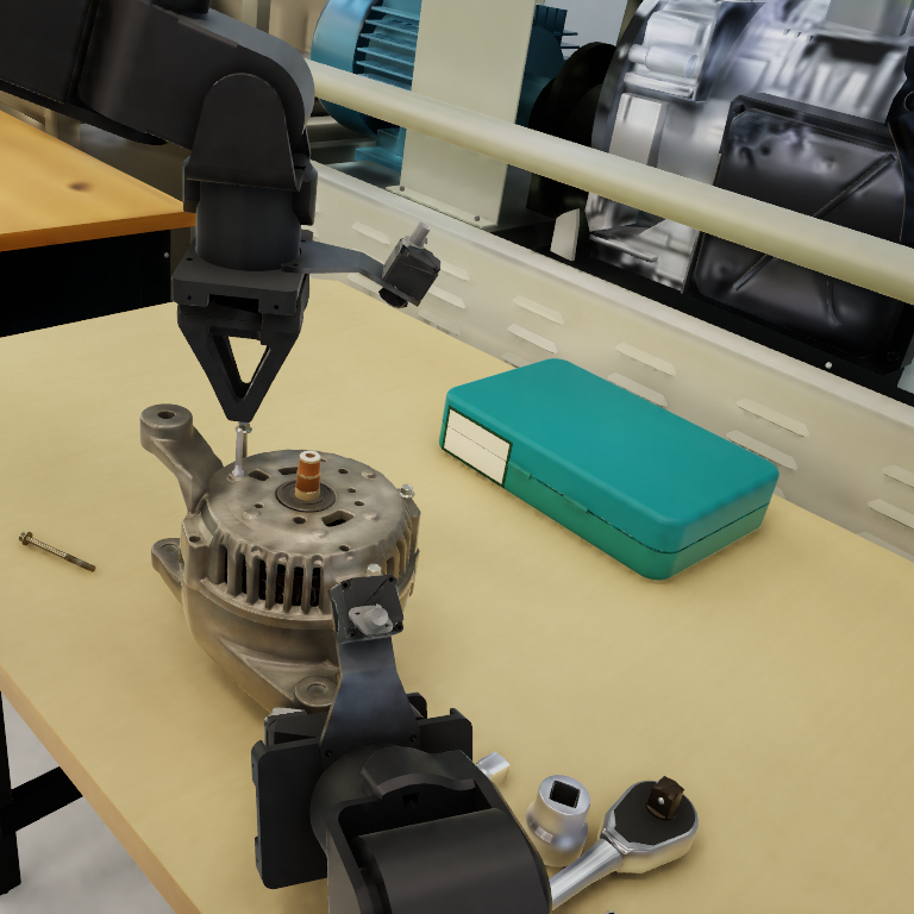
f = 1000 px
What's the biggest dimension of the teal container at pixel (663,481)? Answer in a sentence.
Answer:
It's 26.9 cm long.
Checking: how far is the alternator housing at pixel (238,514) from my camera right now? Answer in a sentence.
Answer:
The alternator housing at pixel (238,514) sits about 55.0 cm away.
